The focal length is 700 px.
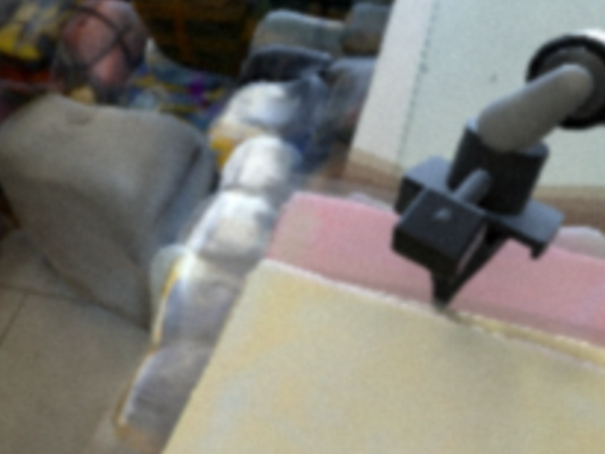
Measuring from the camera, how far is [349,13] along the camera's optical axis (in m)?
1.257

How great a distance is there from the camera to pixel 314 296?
513 millimetres

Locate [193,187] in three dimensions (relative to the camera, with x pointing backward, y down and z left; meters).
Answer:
(-1.367, -0.084, 0.209)

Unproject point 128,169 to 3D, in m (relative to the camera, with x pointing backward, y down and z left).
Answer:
(-1.361, -0.118, 0.333)

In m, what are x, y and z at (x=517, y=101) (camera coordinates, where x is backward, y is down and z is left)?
(-0.412, -0.077, -0.130)

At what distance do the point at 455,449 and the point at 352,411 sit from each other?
67mm

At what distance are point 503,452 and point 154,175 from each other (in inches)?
39.76

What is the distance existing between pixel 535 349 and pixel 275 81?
0.807m

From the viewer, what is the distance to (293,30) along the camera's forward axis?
4.106 feet

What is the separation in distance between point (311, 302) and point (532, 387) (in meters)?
0.157

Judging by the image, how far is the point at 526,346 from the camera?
0.474 m

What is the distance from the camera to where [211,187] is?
1.435 m

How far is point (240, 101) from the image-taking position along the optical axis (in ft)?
3.805

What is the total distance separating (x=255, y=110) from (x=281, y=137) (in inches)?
2.86

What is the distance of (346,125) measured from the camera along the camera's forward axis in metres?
1.090

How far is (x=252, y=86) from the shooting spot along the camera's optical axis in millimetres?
1171

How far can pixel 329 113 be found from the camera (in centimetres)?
111.3

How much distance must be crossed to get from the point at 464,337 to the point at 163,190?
36.33 inches
